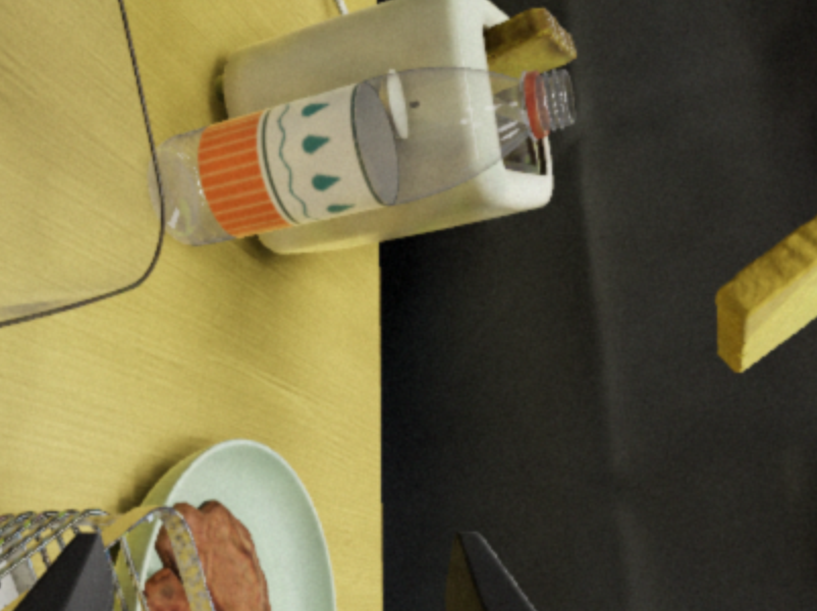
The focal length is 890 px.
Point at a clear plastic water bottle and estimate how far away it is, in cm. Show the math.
Location: (212, 176)
Edge pixels: (353, 83), (379, 207)
Span in pixels = √((379 − 353)² + (207 − 83)²) = 127 px
Actual span ≈ 6.1 cm
Distance = focal length × actual span / span in pixels = 890 × 6.1 / 127 = 42.7 cm
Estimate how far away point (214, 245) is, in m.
0.55
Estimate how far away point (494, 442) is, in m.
0.80
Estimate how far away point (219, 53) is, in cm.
57.2
